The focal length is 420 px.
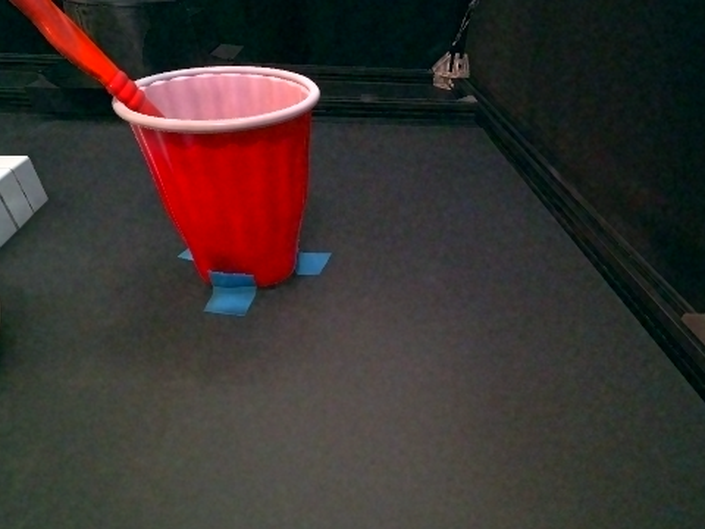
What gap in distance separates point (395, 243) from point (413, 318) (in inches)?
3.07

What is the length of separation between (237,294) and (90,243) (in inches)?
4.85

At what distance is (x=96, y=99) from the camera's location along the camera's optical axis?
0.468m

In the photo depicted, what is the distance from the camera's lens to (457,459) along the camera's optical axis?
178 mm

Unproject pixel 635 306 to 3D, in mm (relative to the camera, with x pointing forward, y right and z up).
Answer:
(250, 175, -26)

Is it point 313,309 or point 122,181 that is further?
point 122,181

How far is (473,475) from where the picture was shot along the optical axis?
6.80 inches

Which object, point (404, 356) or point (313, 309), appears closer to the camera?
point (404, 356)

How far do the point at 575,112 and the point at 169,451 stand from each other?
15.20 inches

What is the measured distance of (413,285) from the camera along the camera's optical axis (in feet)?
0.883

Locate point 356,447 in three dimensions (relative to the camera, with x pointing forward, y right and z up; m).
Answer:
(0.182, 0.002, -0.080)

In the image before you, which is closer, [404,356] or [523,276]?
[404,356]

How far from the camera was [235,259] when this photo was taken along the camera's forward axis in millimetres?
239

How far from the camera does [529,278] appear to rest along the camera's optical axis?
27.8 cm

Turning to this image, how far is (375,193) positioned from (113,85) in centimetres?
21.7

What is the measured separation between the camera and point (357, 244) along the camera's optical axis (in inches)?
12.00

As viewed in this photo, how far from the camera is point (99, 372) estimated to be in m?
0.212
